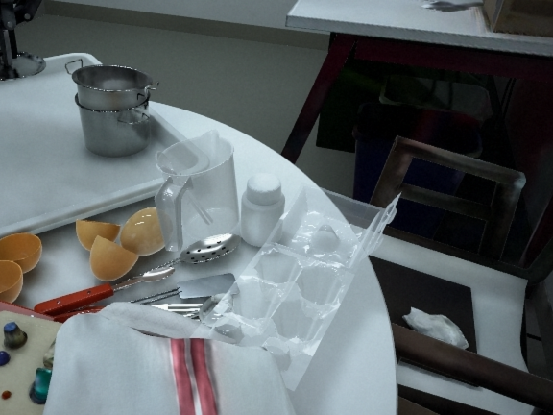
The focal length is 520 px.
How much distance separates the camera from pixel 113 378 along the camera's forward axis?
0.303m

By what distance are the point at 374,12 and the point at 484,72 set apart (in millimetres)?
299

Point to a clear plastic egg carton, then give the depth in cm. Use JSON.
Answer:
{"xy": [308, 245], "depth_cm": 52.7}

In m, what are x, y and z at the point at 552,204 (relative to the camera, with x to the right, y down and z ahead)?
(0.713, -0.009, 1.393)

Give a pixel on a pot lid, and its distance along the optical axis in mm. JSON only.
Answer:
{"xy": [36, 65], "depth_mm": 542}

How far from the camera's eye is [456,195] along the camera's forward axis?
1986 millimetres

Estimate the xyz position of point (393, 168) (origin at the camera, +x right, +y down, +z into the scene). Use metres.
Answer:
(0.229, -0.077, 1.039)

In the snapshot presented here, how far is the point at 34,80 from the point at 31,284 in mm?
496

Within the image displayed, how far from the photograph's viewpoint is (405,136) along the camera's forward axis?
1.712 m

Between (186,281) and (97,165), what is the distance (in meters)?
0.245

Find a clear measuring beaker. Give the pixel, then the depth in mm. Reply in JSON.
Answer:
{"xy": [203, 182], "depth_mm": 491}

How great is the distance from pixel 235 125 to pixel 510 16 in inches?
52.74

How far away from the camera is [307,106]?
135.2cm

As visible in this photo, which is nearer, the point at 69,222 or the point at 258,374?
the point at 258,374

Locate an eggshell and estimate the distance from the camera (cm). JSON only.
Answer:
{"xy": [118, 262], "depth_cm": 47.3}

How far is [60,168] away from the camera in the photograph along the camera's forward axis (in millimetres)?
637

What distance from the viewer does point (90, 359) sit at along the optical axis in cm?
30.4

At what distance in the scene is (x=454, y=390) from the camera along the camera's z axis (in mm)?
843

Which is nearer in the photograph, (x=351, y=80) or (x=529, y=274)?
(x=529, y=274)

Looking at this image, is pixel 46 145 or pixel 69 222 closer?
pixel 69 222

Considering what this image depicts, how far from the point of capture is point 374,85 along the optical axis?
2003mm

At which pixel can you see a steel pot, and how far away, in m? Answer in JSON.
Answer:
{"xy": [106, 136], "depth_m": 0.645}
